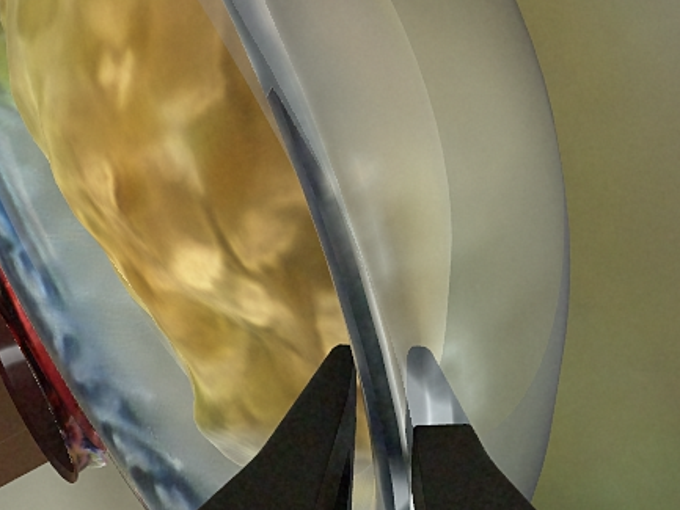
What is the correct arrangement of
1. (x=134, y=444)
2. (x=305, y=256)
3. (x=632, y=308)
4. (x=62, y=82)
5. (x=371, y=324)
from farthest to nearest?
1. (x=134, y=444)
2. (x=632, y=308)
3. (x=62, y=82)
4. (x=305, y=256)
5. (x=371, y=324)

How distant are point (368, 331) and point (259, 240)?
48 mm

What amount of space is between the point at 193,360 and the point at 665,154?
12.1 centimetres

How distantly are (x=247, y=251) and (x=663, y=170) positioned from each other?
0.370 ft

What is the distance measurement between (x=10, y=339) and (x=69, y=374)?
20.93 inches

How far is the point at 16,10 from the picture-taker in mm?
163

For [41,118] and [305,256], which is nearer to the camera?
[305,256]

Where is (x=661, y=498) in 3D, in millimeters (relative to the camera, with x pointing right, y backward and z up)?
(98, -232, -74)

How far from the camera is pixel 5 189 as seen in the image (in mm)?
248

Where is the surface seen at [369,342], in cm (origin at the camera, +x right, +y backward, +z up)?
(0.3, -8.3, -0.9)

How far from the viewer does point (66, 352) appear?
252 mm

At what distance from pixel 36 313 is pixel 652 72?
0.19 m

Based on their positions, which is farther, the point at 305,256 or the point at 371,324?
the point at 305,256

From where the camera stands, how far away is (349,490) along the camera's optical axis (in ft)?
0.35

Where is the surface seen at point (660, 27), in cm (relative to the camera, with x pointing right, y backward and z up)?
(7.3, -17.4, 5.2)

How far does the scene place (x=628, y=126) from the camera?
191 millimetres

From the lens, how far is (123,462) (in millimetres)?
240

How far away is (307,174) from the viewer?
0.252 feet

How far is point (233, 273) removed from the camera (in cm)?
13.8

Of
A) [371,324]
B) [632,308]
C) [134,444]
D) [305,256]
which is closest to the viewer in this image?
[371,324]

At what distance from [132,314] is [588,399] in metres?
0.14

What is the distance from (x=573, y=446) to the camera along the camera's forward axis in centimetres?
25.6
